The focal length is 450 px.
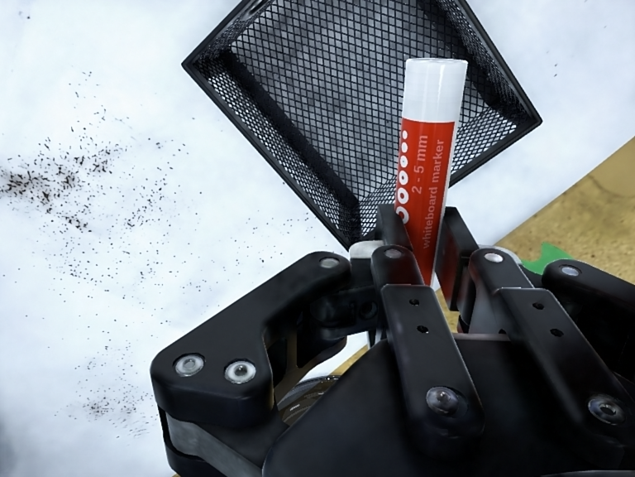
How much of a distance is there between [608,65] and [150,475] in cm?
45.1

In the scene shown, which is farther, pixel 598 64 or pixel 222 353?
pixel 598 64

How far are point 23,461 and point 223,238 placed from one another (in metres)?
0.302

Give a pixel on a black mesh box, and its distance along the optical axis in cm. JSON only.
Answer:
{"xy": [498, 97], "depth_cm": 23.5}

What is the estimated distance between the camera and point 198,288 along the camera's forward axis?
1.005 ft

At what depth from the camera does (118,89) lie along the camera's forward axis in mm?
250

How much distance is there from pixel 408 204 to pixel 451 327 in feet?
0.606

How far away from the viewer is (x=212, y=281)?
30.3cm

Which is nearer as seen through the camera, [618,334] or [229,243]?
[618,334]

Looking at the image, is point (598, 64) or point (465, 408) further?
point (598, 64)

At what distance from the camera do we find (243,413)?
81 mm

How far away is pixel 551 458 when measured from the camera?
71mm

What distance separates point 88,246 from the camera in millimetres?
296

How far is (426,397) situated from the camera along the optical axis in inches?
2.89

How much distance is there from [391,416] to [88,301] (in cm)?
29.5

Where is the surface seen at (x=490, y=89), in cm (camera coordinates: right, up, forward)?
(8.9, 7.7, 23.3)

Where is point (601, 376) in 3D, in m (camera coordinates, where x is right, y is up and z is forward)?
(0.049, -0.024, 0.078)

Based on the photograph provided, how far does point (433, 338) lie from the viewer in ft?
0.287

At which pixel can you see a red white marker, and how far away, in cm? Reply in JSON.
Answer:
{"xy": [427, 151], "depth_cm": 14.2}
